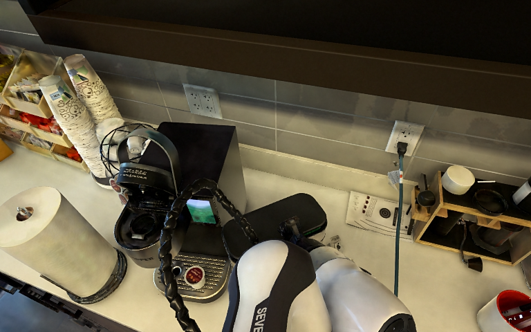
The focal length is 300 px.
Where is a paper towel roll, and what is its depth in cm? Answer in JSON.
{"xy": [65, 230], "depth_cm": 64.2}
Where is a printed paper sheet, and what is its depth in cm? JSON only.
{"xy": [379, 216], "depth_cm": 94.2}
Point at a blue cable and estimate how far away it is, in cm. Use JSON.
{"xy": [397, 266], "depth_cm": 70.2}
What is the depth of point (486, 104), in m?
0.329
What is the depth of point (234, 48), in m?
0.384
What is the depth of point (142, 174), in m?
0.570
